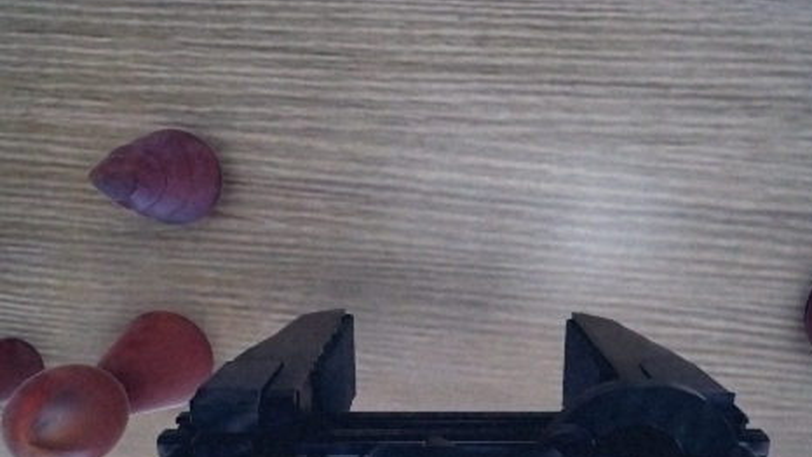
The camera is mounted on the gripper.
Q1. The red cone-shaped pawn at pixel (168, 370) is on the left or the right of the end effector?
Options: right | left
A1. left

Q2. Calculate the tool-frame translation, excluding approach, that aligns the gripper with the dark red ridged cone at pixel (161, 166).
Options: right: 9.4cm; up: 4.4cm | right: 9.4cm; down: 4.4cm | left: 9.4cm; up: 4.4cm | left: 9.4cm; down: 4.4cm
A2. left: 9.4cm; up: 4.4cm

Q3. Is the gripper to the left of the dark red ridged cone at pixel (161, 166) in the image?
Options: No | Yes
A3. No

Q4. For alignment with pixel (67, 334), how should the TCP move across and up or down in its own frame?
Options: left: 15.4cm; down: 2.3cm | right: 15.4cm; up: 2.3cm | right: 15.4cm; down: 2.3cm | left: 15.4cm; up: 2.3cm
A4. left: 15.4cm; down: 2.3cm

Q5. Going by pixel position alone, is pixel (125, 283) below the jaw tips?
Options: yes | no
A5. no

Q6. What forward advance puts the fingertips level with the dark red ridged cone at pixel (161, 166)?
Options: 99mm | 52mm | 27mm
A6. 52mm

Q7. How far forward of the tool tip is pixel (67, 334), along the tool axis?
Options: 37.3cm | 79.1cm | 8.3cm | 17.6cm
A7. 8.3cm

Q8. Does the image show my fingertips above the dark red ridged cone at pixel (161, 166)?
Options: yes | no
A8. no

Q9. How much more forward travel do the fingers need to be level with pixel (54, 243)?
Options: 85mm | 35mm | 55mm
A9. 85mm

